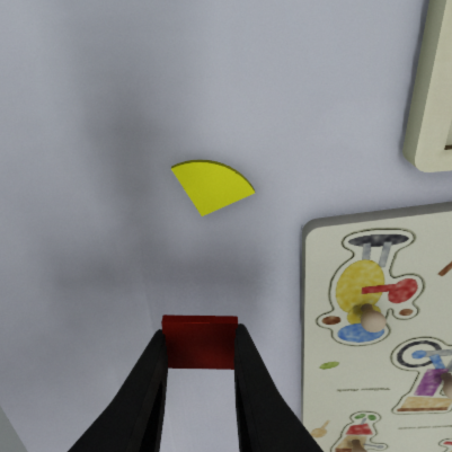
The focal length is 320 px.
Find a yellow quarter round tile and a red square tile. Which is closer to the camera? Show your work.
Yellow quarter round tile: pixel (216, 193), depth ≈ 12.9 cm
Red square tile: pixel (204, 342), depth ≈ 10.7 cm
Comparison: 10.7 < 12.9
Answer: red square tile
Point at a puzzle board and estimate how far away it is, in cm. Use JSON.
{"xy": [338, 384], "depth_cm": 18.1}
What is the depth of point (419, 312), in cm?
15.2
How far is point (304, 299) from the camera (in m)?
0.151
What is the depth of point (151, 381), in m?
0.085
